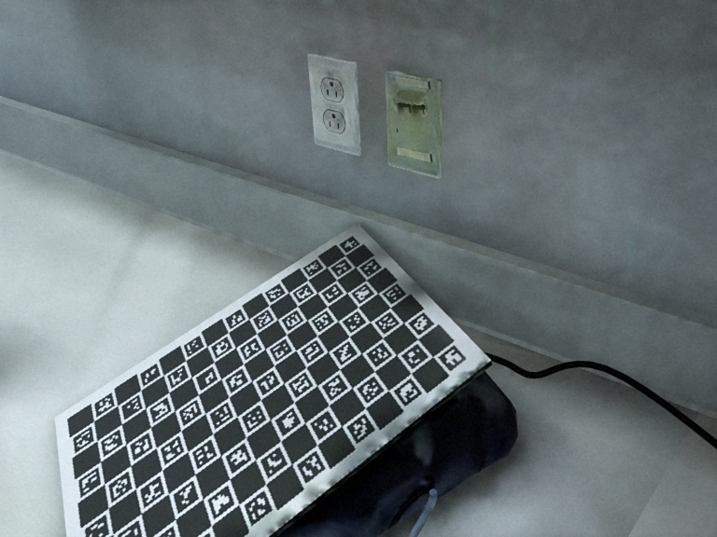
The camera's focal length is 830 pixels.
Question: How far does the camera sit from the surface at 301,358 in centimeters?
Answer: 81.7 cm, roughly.

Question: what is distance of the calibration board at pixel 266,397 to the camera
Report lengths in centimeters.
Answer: About 78.2 cm from the camera.

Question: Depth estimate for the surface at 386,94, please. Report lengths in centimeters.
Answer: Estimated at 91.2 cm.

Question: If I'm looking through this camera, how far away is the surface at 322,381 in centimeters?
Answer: Somewhere near 77.7 cm.

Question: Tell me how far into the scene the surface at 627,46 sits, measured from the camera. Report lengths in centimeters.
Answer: Around 73.1 cm.

